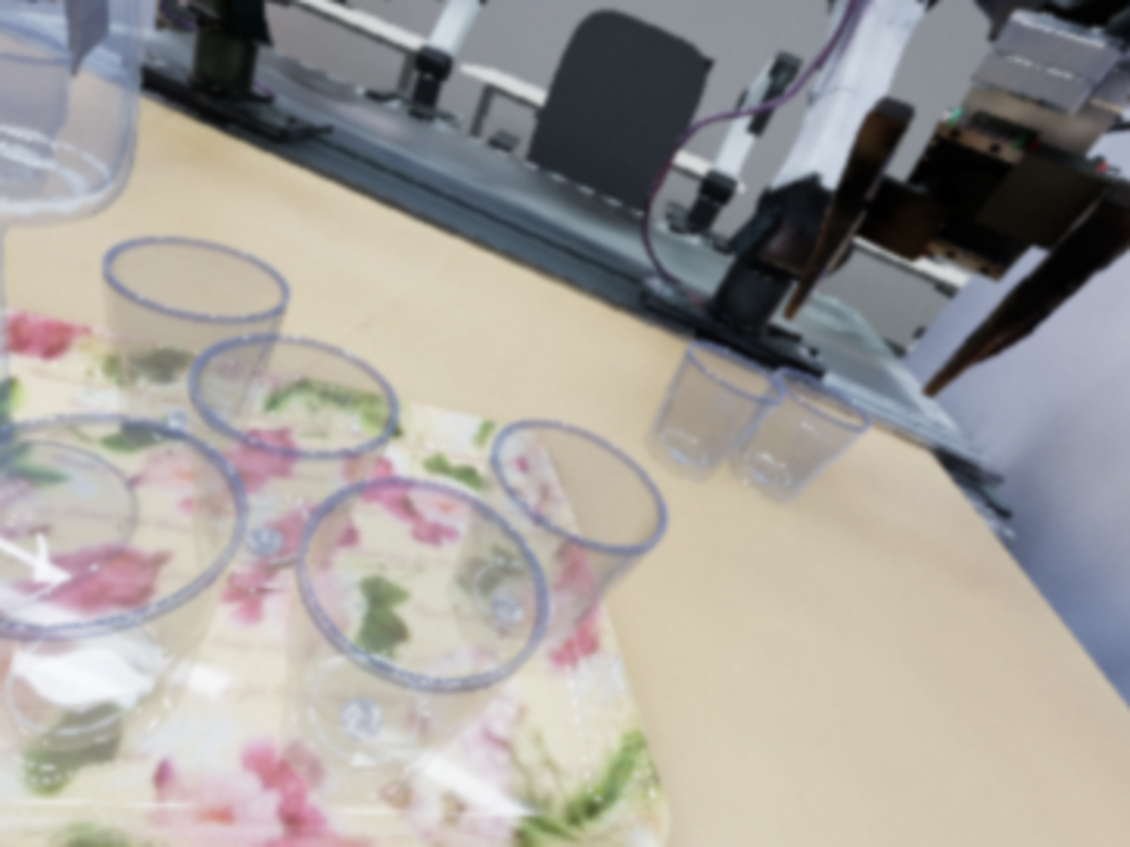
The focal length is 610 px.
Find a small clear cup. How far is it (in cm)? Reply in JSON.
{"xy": [70, 608], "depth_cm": 17.2}
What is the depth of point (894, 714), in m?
0.279
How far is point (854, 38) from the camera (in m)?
0.548
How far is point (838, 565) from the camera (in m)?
0.369
